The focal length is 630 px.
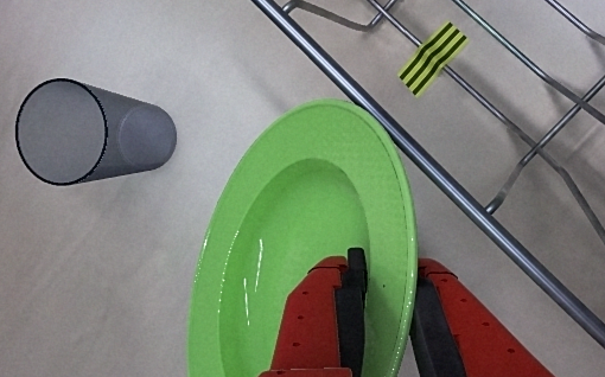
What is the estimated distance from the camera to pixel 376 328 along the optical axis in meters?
0.164

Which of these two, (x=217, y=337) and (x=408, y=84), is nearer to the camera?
(x=217, y=337)

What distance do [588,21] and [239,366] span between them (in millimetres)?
206

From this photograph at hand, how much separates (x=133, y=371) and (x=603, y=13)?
293 mm

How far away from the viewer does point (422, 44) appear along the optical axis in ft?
0.947

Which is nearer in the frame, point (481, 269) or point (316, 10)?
point (316, 10)

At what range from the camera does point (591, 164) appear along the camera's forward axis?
0.274 meters

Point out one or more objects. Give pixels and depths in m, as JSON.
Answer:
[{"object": "transparent cup", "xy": [133, 132], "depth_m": 0.286}]

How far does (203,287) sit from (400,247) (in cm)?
11.3

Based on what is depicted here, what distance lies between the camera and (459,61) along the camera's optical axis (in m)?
0.288

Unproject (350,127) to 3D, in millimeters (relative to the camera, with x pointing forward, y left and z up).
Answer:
(195, -15, 19)

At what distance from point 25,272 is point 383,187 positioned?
0.869 feet

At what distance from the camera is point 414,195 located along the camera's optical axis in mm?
298

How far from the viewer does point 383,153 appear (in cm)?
17.7

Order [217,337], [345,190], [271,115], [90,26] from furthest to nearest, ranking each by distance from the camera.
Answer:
[90,26] > [271,115] > [217,337] > [345,190]

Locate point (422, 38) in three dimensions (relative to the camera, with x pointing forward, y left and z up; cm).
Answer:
(29.3, -5.6, 7.0)

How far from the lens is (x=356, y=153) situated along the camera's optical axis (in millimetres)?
190

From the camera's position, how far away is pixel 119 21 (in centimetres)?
34.0
